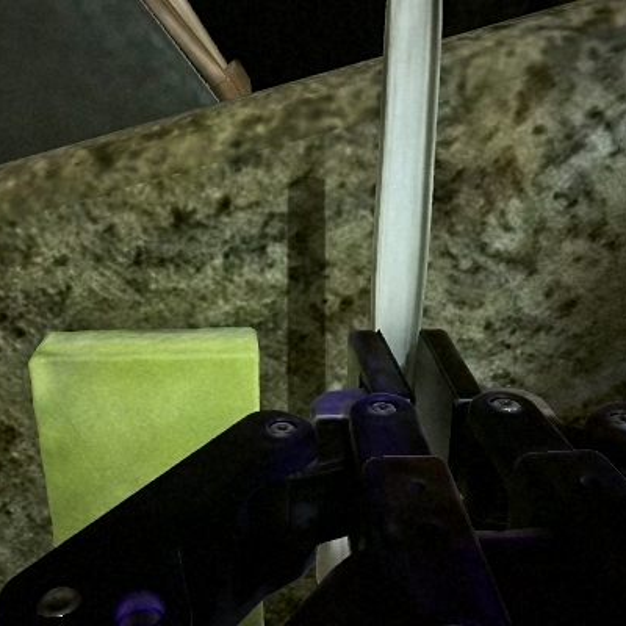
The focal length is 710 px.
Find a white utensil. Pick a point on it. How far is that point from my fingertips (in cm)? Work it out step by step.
Where the fingertips would meet: at (392, 367), depth ≈ 17.1 cm
White utensil: at (399, 279), depth ≈ 16.2 cm
Ahead = object depth - fingertip depth = 16.2 - 17.1 = -0.9 cm
Right of the fingertips ≈ 0.0 cm
Down from the fingertips ≈ -2.1 cm
Straight-line distance = √(ahead² + right² + down²) = √((-0.9)² + 0.0² + (-2.1)²) = 2.3 cm
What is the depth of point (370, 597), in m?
0.09
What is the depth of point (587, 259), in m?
0.22
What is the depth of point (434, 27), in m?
0.14
